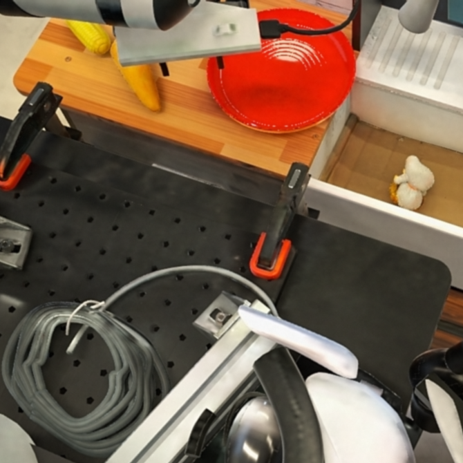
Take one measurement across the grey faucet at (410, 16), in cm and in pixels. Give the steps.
Real size ~ 3.9 cm
Edges: (398, 16), (433, 16)
Size in pixels = 433 - 398 = 35 px
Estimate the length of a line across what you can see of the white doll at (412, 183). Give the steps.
Real size ~ 5.8 cm
Edges: (398, 205), (425, 166)
Size in pixels = sqrt((425 - 398)**2 + (205 - 166)**2) = 47 px
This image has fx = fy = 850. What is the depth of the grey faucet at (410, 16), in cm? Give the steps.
Depth = focal length * real size / size in pixels = 850 * 3.9 / 35 = 94.7 cm
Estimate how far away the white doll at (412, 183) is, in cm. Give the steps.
Depth = focal length * real size / size in pixels = 850 * 5.8 / 47 = 104.9 cm
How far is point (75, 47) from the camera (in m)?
1.086
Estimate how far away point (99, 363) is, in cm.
72.5
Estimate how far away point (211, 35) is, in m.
0.793
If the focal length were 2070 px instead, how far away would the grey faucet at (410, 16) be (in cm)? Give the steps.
Depth = focal length * real size / size in pixels = 2070 * 3.9 / 35 = 230.7 cm
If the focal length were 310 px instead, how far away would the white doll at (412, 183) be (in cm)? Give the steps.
Depth = focal length * real size / size in pixels = 310 * 5.8 / 47 = 38.3 cm
